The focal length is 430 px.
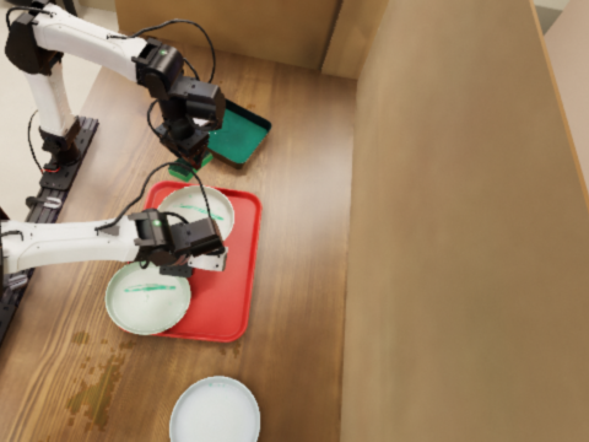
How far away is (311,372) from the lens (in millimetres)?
982

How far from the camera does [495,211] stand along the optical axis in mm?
477

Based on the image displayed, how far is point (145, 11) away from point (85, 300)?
91.3 centimetres

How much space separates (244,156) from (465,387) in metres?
0.906

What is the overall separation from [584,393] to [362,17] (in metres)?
1.197

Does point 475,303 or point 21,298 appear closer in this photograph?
point 475,303

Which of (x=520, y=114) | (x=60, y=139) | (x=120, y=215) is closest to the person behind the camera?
(x=520, y=114)

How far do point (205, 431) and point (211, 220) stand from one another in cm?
45.6

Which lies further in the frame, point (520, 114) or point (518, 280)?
point (520, 114)

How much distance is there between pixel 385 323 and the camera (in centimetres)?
76.6

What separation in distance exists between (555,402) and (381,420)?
16.43 inches

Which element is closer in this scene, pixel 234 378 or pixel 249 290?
pixel 234 378

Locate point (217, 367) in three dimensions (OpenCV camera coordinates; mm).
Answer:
(-172, 328, 956)

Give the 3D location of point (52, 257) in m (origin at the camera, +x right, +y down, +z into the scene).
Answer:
(-0.351, 0.053, 0.622)

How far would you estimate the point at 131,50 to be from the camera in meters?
0.746

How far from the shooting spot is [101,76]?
130.6cm

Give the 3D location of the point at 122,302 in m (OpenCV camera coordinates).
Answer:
(-0.390, 0.185, 0.970)

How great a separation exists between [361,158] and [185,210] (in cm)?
49.6

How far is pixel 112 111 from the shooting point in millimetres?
1250

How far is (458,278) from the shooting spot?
0.534 meters

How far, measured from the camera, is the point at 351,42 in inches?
52.81

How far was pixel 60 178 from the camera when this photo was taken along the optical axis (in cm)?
108.8

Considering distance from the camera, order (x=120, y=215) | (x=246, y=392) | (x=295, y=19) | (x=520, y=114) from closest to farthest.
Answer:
(x=520, y=114) → (x=120, y=215) → (x=246, y=392) → (x=295, y=19)
